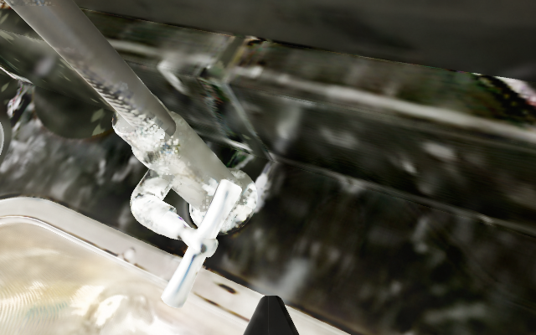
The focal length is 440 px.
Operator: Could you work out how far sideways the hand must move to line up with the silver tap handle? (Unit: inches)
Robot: The sideways correction needed to align the end effector with the silver tap handle is 1.1 inches to the left.
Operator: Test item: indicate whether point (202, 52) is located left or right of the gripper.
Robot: Aligning the TCP with point (202, 52) requires a shift to the left.
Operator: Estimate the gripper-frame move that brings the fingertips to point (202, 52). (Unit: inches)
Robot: Using the gripper's own axes, the move from the fingertips to point (202, 52) is 1.3 inches to the left, 1.4 inches up and 5.6 inches forward.
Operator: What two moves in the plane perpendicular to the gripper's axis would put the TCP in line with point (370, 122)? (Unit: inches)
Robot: To line the gripper up with point (370, 122) in its own frame, it should move 1.6 inches to the right and 0.7 inches up.
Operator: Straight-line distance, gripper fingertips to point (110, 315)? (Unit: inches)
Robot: From the fingertips, the distance to point (110, 315) comes to 16.4 inches.
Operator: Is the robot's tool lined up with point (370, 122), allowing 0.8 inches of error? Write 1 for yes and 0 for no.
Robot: 0
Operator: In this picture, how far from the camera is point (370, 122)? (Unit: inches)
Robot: Seen from the camera, point (370, 122) lies at a depth of 7.2 inches.
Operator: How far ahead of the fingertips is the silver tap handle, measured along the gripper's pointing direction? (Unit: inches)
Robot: In the gripper's forward direction, the gap from the tips to the silver tap handle measures 2.9 inches.
